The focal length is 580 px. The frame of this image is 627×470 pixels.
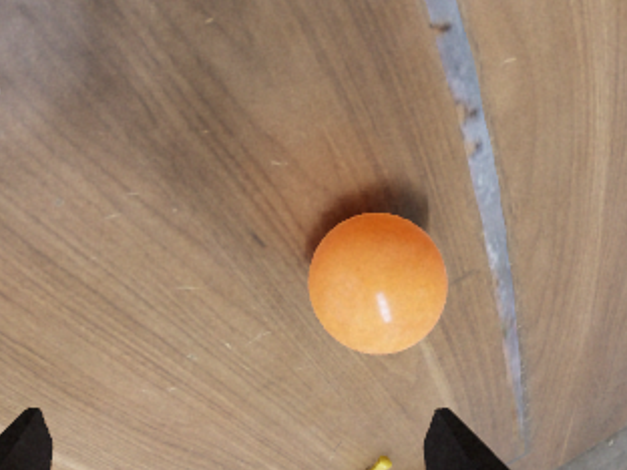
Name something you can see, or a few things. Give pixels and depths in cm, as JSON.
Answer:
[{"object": "orange", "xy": [352, 278], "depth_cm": 27.6}]

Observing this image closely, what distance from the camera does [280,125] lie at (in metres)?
0.266

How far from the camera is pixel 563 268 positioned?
45.2cm

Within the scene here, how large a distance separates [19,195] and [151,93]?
7.5 cm

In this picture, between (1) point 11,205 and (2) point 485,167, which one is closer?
(1) point 11,205

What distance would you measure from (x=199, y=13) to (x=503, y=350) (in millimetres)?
417

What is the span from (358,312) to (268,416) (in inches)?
7.98

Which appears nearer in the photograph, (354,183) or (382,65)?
(382,65)

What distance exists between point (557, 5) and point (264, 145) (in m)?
0.171

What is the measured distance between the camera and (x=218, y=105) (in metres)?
0.247

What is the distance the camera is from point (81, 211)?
25.4 cm

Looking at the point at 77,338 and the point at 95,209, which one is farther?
the point at 77,338

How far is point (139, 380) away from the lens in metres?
0.352

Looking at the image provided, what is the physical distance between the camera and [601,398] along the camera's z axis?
30.00 inches

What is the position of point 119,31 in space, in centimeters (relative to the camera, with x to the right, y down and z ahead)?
(-7.2, -8.1, 20.7)

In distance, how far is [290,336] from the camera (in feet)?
1.241

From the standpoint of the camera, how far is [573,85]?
12.43 inches

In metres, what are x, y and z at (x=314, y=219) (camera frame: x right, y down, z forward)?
(0.001, -0.008, 0.315)
